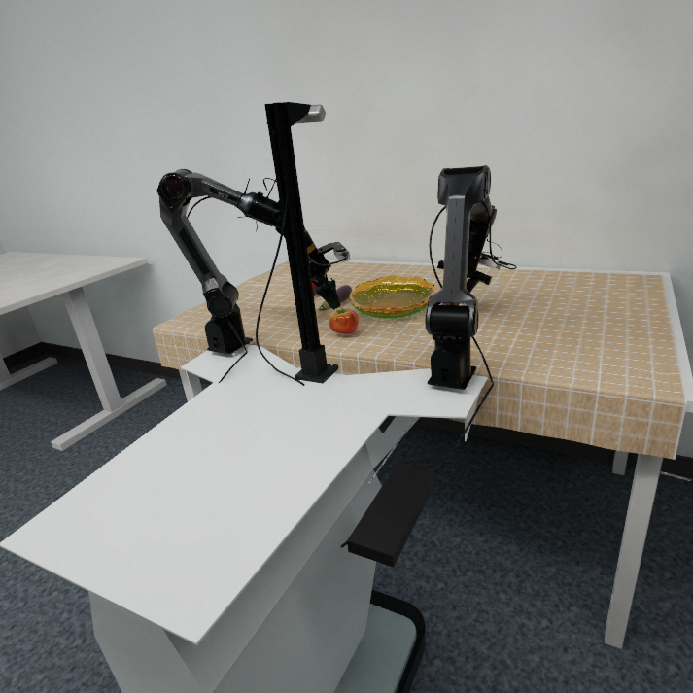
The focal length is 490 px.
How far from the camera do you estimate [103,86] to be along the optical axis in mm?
2229

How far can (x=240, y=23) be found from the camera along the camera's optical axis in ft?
5.931

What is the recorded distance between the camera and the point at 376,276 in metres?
1.748

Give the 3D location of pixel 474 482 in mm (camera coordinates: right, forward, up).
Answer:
(481, 1809, -510)

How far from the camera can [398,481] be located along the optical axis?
781 mm

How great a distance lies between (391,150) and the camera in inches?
68.52

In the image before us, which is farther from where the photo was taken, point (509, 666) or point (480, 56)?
point (480, 56)

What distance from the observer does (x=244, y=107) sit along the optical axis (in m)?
1.943

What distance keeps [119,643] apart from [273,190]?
1.694m

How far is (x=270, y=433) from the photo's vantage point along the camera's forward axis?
0.914 metres

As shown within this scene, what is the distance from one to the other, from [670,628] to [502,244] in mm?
1214

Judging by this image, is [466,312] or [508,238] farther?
[508,238]

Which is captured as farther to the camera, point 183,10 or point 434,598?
point 183,10

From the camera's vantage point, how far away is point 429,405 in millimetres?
942

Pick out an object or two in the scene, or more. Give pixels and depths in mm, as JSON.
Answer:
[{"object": "orange clear plate", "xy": [398, 295], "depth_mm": 1471}]

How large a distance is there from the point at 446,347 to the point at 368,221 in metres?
1.075

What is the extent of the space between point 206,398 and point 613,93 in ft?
4.559

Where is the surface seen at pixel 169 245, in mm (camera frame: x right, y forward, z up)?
(-883, 2456, 505)
